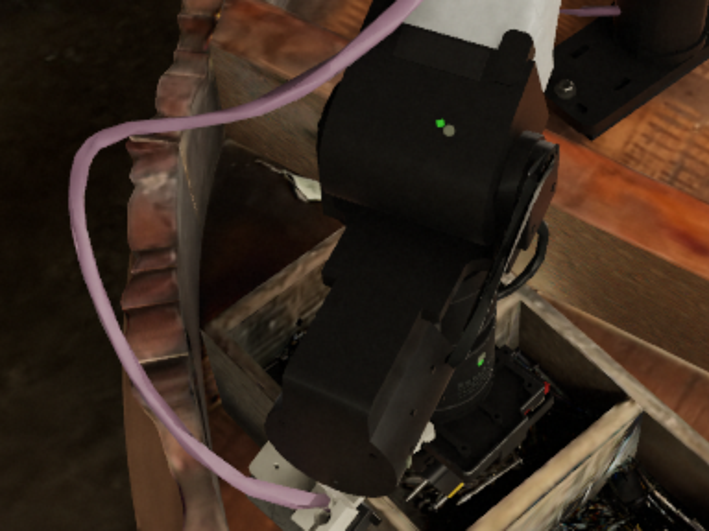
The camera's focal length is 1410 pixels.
Need depth of point column 281, row 436 from the camera.
=> 54.9 centimetres
quick check: point column 543, row 507 or point column 580, row 48 closer to cam?
=> point column 543, row 507
Would point column 329, row 2 be more than 44 centimetres from the camera in this shot?
=> yes
What is the distance between the camera and point column 348, row 207?
=> 56.0 centimetres
Can you tell me whether point column 672, row 50 or point column 588, row 235 is closer to the camera?
=> point column 588, row 235
Give an estimate of the distance between point column 543, row 507 and point column 588, row 235.
=> 17.6 centimetres
Please compute the straight-line distance between point column 329, row 2 and point column 580, row 48.
=> 19.3 centimetres
Estimate, in the real 3D scene, the distance from point column 281, row 436 to point column 672, row 50.
=> 51.6 centimetres
